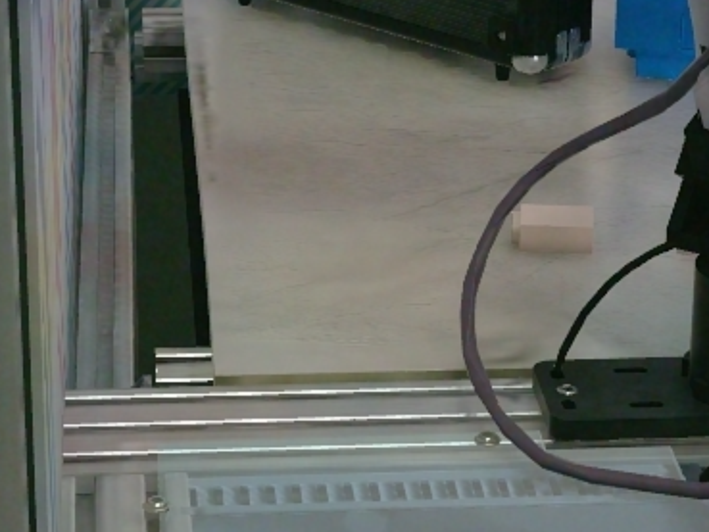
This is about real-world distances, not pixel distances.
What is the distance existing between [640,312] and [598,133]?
6.15 inches

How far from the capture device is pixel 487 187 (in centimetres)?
151.9

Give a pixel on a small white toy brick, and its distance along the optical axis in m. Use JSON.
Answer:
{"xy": [565, 225], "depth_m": 1.420}

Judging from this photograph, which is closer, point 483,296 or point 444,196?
point 483,296

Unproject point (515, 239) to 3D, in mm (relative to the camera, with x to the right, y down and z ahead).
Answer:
(85, -14, 1427)

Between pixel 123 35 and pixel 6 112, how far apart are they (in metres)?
1.054

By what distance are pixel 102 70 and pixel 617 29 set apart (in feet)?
1.288

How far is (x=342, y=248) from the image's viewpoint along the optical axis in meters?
1.429

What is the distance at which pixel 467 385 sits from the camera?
1.267 meters

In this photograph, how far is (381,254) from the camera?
1.422 m

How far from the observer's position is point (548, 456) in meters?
1.172

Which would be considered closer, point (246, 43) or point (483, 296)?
point (483, 296)

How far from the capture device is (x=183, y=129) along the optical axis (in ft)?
6.107

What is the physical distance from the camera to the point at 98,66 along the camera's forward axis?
1.885 meters

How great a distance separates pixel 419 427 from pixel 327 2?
617 millimetres

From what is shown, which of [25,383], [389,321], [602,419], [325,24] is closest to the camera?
[602,419]

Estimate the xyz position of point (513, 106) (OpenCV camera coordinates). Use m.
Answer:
(0.098, -0.098, 1.654)

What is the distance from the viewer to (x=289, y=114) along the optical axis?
1.637 m
